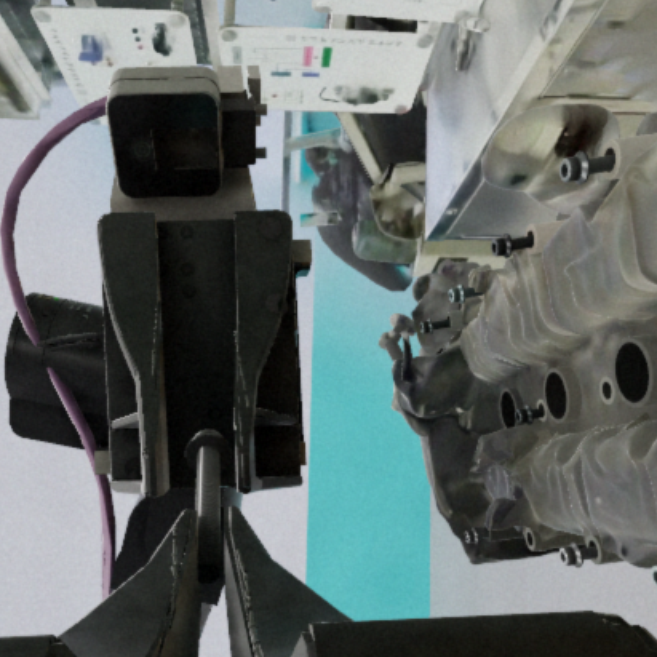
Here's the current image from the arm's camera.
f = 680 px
The surface at 146,349 from the surface at 529,523, distance?
(A) 41 cm (B) 58 cm (C) 29 cm

C

The surface at 221,411 from the dark grey bolt @ 208,464, distance?
(A) 9 cm (B) 27 cm (C) 15 cm

A

The surface at 136,309 from the surface at 632,349, distance?
(A) 22 cm (B) 33 cm

A

